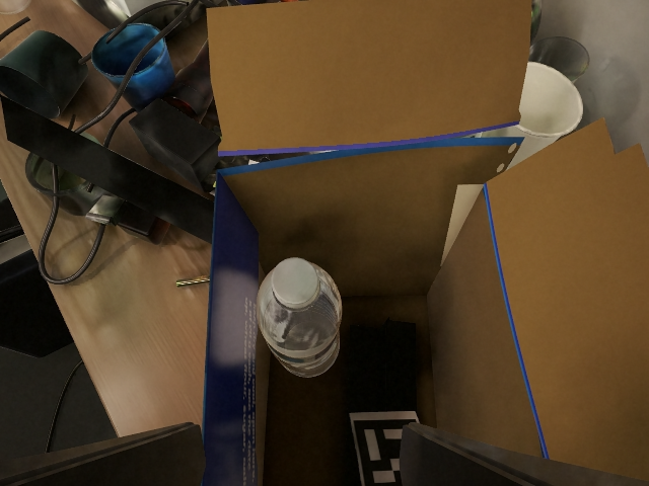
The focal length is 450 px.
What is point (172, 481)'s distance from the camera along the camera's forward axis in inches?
2.86

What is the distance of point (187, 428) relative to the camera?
0.080 meters

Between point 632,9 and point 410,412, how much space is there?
0.464m

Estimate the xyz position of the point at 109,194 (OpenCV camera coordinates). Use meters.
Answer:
(-0.240, -0.054, 0.500)

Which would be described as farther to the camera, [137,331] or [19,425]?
[19,425]

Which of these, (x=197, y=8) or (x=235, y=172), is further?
(x=197, y=8)

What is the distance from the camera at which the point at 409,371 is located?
16.80 inches

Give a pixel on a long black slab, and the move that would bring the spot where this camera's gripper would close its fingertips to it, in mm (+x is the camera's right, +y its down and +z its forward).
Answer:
(122, 171), offset (-197, -112, 358)

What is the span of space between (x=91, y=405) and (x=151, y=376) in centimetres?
69.6

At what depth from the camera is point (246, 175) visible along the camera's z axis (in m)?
0.271

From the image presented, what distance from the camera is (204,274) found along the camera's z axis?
478 millimetres

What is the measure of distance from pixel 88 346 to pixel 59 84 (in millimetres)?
305

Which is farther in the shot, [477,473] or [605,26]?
[605,26]

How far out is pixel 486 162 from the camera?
0.284 meters

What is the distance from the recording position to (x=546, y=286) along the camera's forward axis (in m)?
0.205

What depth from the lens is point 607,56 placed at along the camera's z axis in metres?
0.509

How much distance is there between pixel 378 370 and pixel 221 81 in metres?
0.299

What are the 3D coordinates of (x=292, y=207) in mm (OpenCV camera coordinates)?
(-22, -25, 310)
